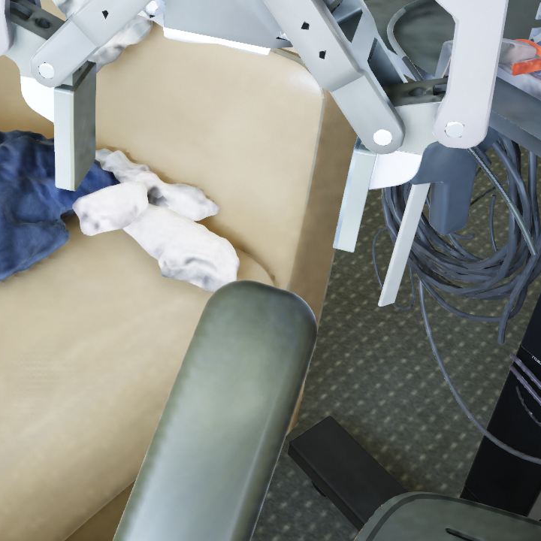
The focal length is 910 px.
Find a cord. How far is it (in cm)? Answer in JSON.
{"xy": [519, 222], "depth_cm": 73.1}
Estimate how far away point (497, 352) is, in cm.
154.4
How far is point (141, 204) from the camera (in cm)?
97.7
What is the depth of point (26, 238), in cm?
91.9
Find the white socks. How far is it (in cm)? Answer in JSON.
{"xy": [205, 255], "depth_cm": 95.2}
